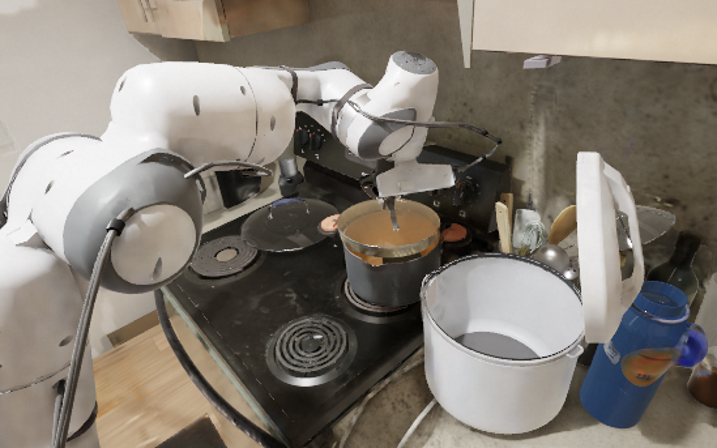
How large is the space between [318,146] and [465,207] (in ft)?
1.794

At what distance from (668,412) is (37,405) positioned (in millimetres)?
921

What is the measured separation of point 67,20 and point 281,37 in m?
0.941

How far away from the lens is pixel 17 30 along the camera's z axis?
5.029 feet

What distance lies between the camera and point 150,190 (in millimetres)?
309

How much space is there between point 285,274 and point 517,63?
0.737m

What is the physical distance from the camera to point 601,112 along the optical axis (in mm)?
774

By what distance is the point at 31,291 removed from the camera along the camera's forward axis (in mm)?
313

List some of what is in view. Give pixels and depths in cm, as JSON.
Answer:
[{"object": "large blue water bottle", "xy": [665, 329], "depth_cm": 58.7}, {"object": "glass lid", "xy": [276, 225], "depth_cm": 122.2}, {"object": "white rice cooker", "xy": [526, 299], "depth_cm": 84.7}, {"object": "black oven door handle", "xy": [246, 425], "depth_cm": 79.5}]

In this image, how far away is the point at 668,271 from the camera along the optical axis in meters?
0.744

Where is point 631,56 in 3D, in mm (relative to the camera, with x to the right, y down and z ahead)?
(312, -191, 480)

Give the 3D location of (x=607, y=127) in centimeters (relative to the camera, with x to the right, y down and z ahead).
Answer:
(46.1, -17.9, 77.6)

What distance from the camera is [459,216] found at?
96.0 cm

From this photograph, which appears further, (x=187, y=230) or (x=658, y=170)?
(x=658, y=170)

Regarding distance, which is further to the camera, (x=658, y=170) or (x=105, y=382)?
(x=105, y=382)

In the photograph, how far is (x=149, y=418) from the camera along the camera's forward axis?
6.024ft

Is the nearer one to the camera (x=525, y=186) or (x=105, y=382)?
(x=525, y=186)

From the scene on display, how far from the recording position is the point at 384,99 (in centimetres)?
59.9
